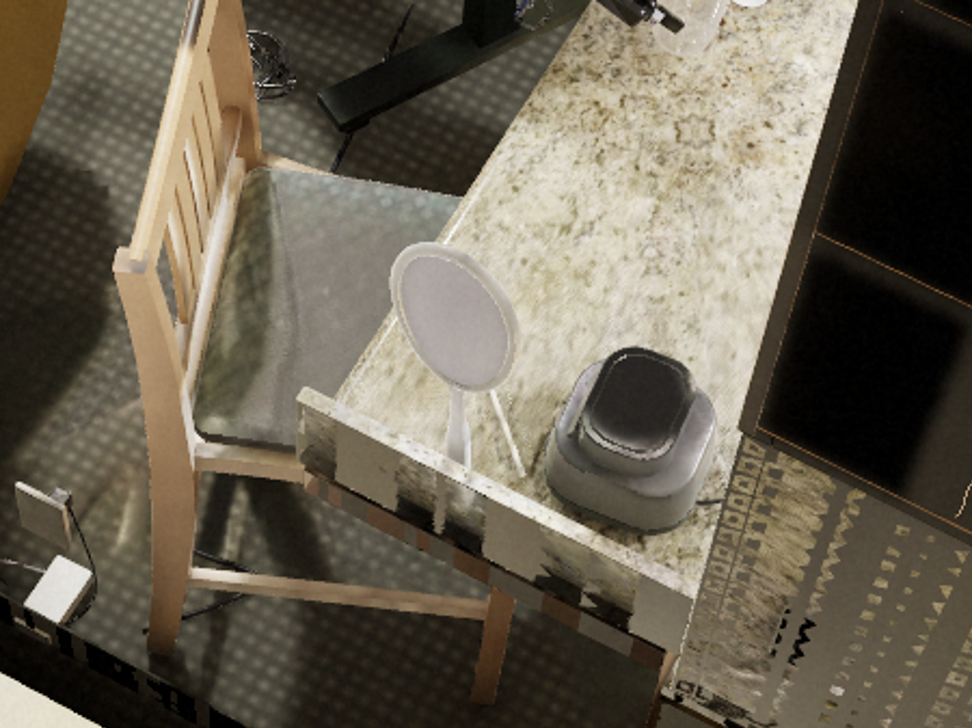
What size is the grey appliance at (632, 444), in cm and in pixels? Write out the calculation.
Real span ≈ 18.9 cm
Edges: (599, 520), (671, 358)
Apparent span = √((671 - 599)² + (520 - 358)²) = 177 px
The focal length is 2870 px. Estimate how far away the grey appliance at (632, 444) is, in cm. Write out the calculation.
Depth = focal length · real span / apparent span = 2870 · 18.9 / 177 = 306.5 cm
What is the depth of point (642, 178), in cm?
329.0
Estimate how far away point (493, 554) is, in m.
3.067
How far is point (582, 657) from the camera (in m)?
4.061
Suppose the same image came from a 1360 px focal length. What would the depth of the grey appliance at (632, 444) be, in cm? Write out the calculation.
Depth = focal length · real span / apparent span = 1360 · 18.9 / 177 = 145.2 cm
